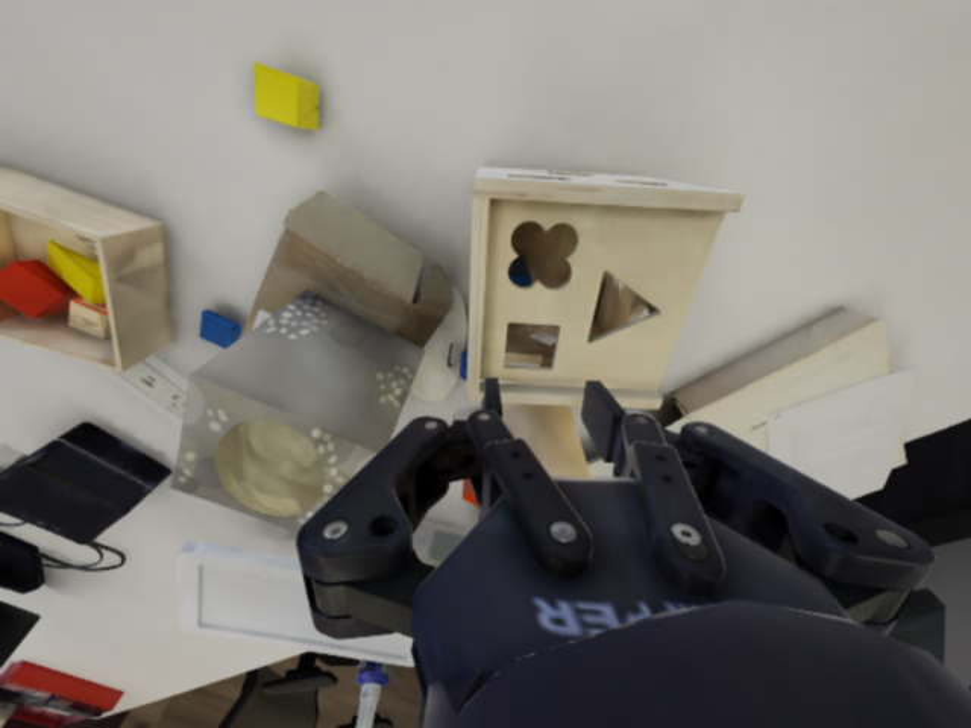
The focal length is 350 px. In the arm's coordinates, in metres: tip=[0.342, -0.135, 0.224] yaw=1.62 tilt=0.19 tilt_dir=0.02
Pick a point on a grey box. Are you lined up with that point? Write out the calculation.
Grey box: at (264, 452)
Spot straight below the gripper: (518, 299)
Offset right in the image ≈ -0.160 m
Offset up in the image ≈ -0.059 m
Image right, in the arm's axes = (cos(yaw), sin(yaw)) = (cos(1.62), sin(1.62)) = (-0.049, 0.999)
Image up, in the arm's axes = (-sin(yaw), cos(yaw)) = (-0.999, -0.049)
Move = offset right × image right + offset up × image up = -0.160 × (-0.049, 0.999) + (-0.059) × (-0.999, -0.049) = (0.067, -0.157) m
Goal = tip + move = (0.342, -0.135) + (0.067, -0.157) = (0.409, -0.292) m
Distance to move = √(0.067² + (-0.157)²) = 0.171 m
Lined up (within 0.02 m)? 0.171 ≥ 0.02, so no
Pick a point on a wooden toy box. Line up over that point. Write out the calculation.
Wooden toy box: at (589, 302)
Spot straight below the gripper: (518, 299)
Offset right in the image ≈ 0.037 m
Offset up in the image ≈ 0.022 m
Image right, in the arm's axes = (cos(yaw), sin(yaw)) = (cos(1.62), sin(1.62)) = (-0.049, 0.999)
Image up, in the arm's axes = (-sin(yaw), cos(yaw)) = (-0.999, -0.049)
Move = offset right × image right + offset up × image up = 0.037 × (-0.049, 0.999) + 0.022 × (-0.999, -0.049) = (-0.024, 0.036) m
Goal = tip + move = (0.342, -0.135) + (-0.024, 0.036) = (0.318, -0.099) m
Distance to move = √((-0.024)² + 0.036²) = 0.043 m
Lined up to begin with (within 0.02 m)? 0.043 ≥ 0.02, so no
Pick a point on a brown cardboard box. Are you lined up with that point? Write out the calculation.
Brown cardboard box: at (302, 258)
Spot straight below the gripper: (518, 299)
Offset right in the image ≈ -0.175 m
Offset up in the image ≈ 0.024 m
Image right, in the arm's axes = (cos(yaw), sin(yaw)) = (cos(1.62), sin(1.62)) = (-0.049, 0.999)
Image up, in the arm's axes = (-sin(yaw), cos(yaw)) = (-0.999, -0.049)
Move = offset right × image right + offset up × image up = -0.175 × (-0.049, 0.999) + 0.024 × (-0.999, -0.049) = (-0.015, -0.176) m
Goal = tip + move = (0.342, -0.135) + (-0.015, -0.176) = (0.327, -0.311) m
Distance to move = √((-0.015)² + (-0.176)²) = 0.177 m
Lined up (within 0.02 m)? 0.177 ≥ 0.02, so no
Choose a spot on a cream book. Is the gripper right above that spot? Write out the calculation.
Cream book: at (844, 354)
Spot straight below the gripper: (518, 299)
Offset right in the image ≈ 0.326 m
Offset up in the image ≈ -0.058 m
Image right, in the arm's axes = (cos(yaw), sin(yaw)) = (cos(1.62), sin(1.62)) = (-0.049, 0.999)
Image up, in the arm's axes = (-sin(yaw), cos(yaw)) = (-0.999, -0.049)
Move = offset right × image right + offset up × image up = 0.326 × (-0.049, 0.999) + (-0.058) × (-0.999, -0.049) = (0.042, 0.329) m
Goal = tip + move = (0.342, -0.135) + (0.042, 0.329) = (0.384, 0.194) m
Distance to move = √(0.042² + 0.329²) = 0.332 m
Lined up (within 0.02 m)? 0.332 ≥ 0.02, so no
